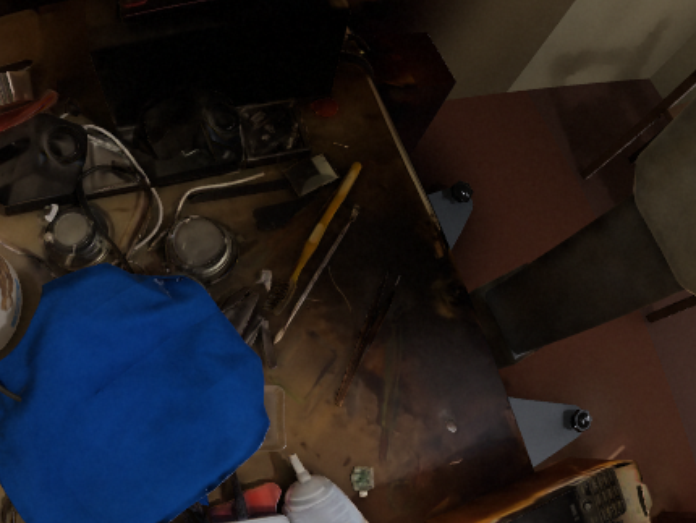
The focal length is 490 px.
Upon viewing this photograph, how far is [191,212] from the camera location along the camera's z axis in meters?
0.469

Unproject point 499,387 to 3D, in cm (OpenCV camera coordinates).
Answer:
(15.6, 13.3, 47.8)

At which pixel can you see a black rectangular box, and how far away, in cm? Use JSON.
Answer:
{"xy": [303, 46], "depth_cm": 45.4}

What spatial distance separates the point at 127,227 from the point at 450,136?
1.265 m

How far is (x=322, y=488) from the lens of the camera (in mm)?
381

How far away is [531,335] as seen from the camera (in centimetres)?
57.1

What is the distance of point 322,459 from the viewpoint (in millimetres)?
419

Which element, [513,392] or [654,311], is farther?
[654,311]

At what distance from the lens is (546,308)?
1.734 feet

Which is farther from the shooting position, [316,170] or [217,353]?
[316,170]

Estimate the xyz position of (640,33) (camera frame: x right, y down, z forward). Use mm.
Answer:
(1152, -874, 1518)

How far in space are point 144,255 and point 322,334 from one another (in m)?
0.188

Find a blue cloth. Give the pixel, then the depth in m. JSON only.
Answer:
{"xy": [164, 355], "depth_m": 0.327}

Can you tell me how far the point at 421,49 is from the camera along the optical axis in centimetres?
115.0

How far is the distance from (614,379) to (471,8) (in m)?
1.189

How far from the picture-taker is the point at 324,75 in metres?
0.511

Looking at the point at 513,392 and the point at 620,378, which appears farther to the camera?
the point at 620,378

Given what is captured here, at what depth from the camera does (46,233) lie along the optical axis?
15.97 inches

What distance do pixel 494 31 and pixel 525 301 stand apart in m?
1.032
